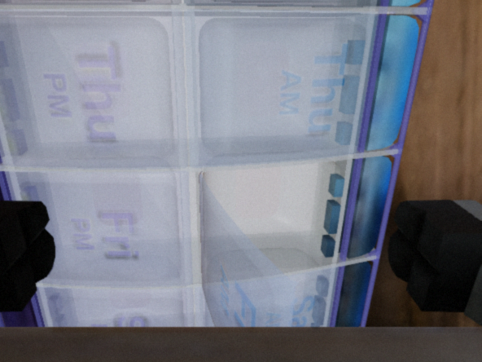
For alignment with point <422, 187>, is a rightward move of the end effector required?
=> yep
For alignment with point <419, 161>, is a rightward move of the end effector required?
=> yep
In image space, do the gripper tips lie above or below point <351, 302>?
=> above
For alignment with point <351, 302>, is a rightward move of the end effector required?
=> yep
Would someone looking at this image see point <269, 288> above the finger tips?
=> nope
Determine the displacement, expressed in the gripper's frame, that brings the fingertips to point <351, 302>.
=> right by 1.6 inches, down by 1.4 inches and forward by 0.6 inches
